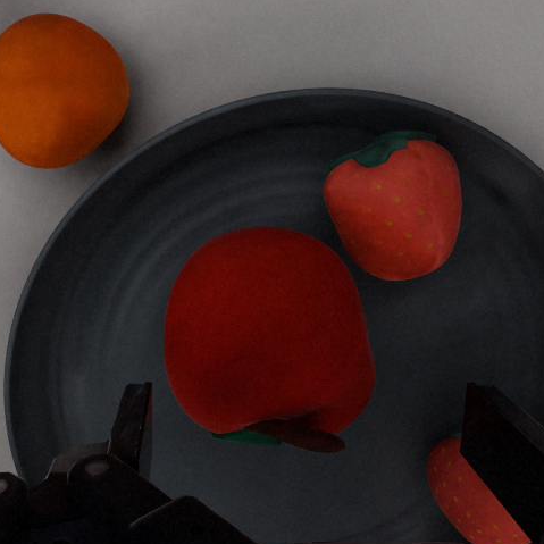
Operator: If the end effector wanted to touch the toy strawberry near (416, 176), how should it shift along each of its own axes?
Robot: 1.7 inches right, 2.4 inches up, 1.5 inches forward
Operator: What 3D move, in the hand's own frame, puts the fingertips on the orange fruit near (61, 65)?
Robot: 3.0 inches left, 3.8 inches up, 1.9 inches forward
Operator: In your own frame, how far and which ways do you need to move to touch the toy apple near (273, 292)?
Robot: 0.3 inches left, 1.1 inches up, 0.6 inches forward
